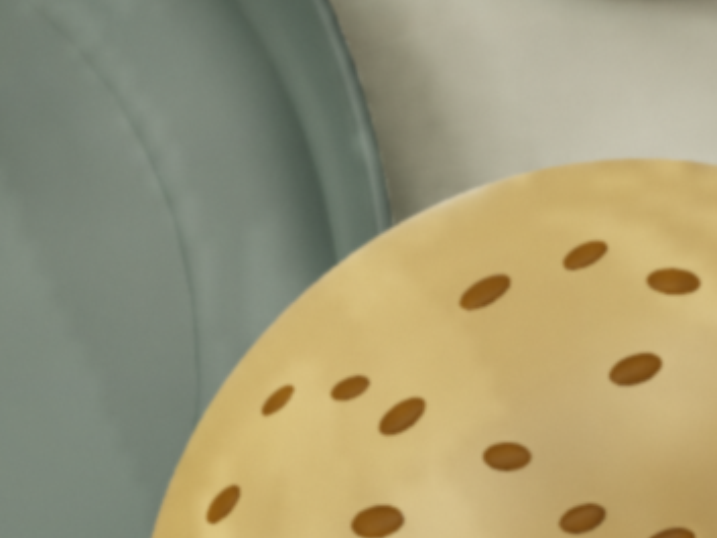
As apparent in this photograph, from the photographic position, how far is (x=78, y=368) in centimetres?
21.9

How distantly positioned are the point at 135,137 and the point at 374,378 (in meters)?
0.15

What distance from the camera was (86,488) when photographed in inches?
8.46

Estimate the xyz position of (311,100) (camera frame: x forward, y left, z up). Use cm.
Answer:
(19.8, 0.7, 2.5)

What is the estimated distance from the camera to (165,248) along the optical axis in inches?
8.64

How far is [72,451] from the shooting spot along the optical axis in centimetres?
21.7

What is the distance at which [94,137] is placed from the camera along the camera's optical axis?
8.91 inches

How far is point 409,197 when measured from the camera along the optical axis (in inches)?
8.58

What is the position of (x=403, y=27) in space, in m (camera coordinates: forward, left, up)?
(0.224, -0.008, 0.040)

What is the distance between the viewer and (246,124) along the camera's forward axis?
219 millimetres

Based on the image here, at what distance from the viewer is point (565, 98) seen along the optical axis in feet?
0.70

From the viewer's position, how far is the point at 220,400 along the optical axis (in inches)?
3.63

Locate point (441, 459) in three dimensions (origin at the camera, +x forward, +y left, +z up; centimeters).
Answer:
(7.9, -0.5, -1.1)
